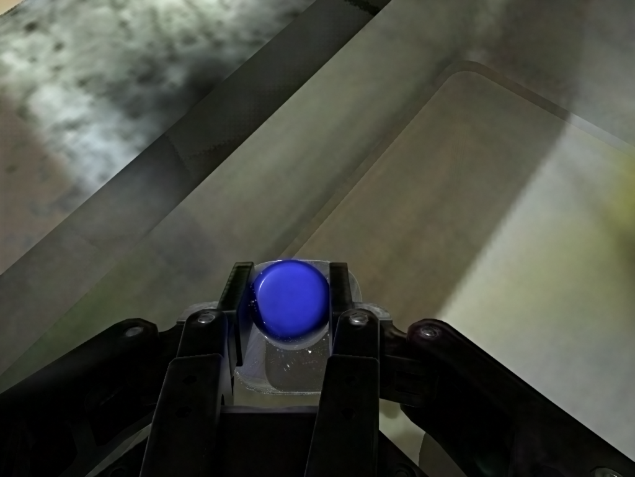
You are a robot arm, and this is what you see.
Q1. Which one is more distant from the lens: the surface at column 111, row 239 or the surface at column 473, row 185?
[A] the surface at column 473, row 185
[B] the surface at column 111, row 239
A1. [A]

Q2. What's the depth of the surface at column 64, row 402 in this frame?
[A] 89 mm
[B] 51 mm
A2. [A]

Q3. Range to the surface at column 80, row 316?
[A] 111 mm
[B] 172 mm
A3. [B]

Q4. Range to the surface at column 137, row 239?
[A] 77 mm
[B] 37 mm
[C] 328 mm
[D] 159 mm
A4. [D]

